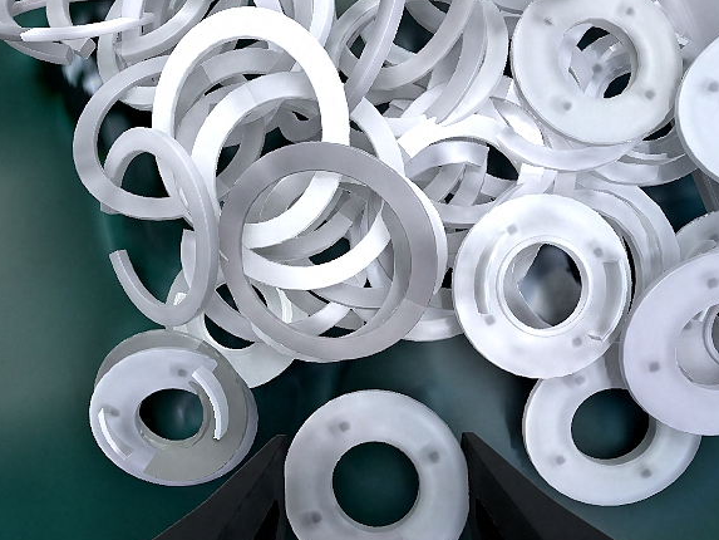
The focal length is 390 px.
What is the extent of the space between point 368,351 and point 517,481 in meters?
0.040

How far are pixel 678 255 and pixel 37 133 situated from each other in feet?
0.670

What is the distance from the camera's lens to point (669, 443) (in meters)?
0.104

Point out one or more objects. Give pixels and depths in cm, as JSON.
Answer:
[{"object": "flat ring", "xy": [218, 24], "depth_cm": 8.6}, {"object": "flanged disc", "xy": [146, 364], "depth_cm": 10.4}]

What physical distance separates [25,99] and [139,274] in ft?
0.249

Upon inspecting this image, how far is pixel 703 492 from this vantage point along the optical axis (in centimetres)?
11.1

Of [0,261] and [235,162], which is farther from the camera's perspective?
[0,261]

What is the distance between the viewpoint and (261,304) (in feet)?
0.316

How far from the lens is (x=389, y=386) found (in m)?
0.119

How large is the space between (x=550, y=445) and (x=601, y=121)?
0.085 m

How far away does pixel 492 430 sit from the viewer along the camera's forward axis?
11.6 cm

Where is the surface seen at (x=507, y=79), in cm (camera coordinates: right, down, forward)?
(3.8, -4.9, 10.4)

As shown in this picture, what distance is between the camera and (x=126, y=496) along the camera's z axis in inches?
4.72

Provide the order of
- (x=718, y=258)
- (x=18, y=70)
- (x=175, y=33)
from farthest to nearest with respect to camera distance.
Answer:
(x=18, y=70) → (x=175, y=33) → (x=718, y=258)

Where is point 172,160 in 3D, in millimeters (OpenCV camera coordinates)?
(-43, -25, 90)

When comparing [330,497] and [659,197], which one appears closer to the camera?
[330,497]

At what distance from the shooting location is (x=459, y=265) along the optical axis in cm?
9.6

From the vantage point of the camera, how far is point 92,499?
0.395 ft
